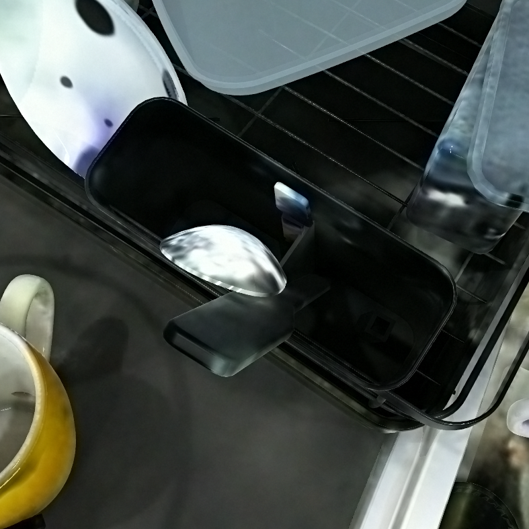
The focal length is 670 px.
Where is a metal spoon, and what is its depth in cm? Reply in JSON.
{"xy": [253, 270], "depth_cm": 20.1}
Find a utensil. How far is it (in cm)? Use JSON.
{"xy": [296, 208], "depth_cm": 26.7}
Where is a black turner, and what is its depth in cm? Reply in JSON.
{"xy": [230, 343], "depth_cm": 16.7}
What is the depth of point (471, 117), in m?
0.339
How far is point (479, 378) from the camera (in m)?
0.406
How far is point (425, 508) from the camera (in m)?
0.370
